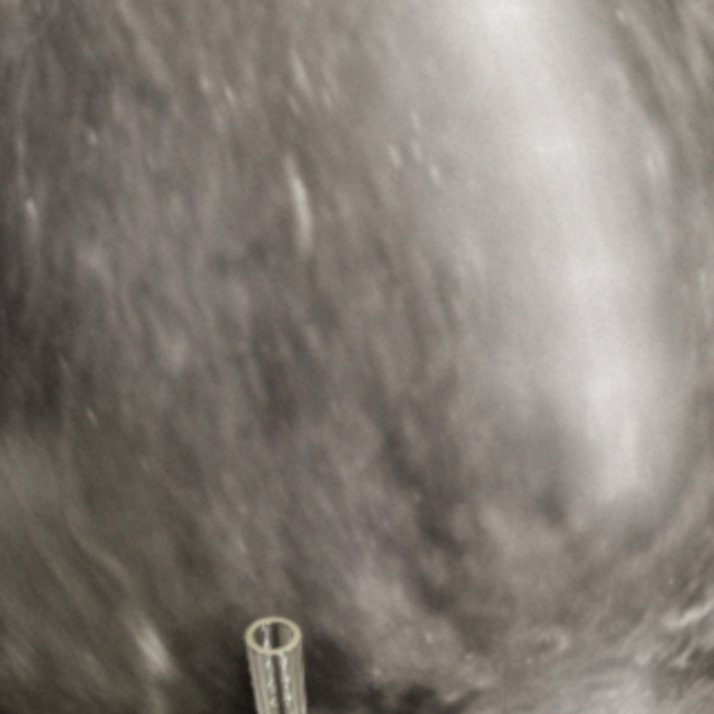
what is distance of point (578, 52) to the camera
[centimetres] 6.6 cm
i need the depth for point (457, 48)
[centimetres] 6.5 cm
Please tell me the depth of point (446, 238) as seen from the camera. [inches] 2.8 in
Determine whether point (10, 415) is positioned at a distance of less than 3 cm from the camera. No
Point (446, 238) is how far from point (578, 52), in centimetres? 3.9 cm
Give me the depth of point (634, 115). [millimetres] 68 mm
